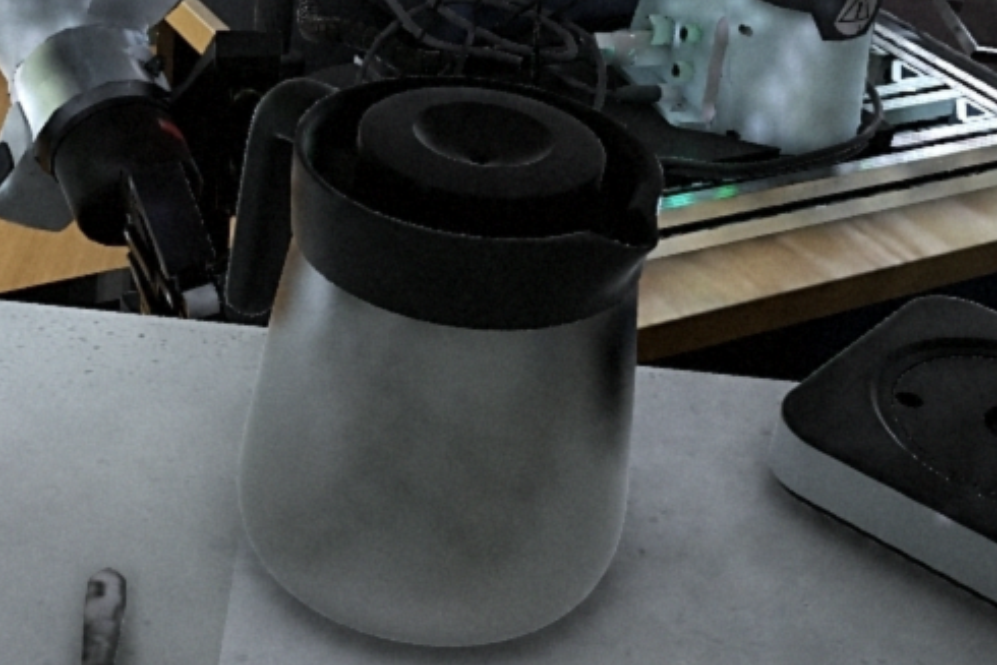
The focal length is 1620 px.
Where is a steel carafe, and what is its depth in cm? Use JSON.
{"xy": [444, 363], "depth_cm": 54.7}
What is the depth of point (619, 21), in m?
1.358
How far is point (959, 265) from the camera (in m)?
1.207
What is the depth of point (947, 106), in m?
1.331
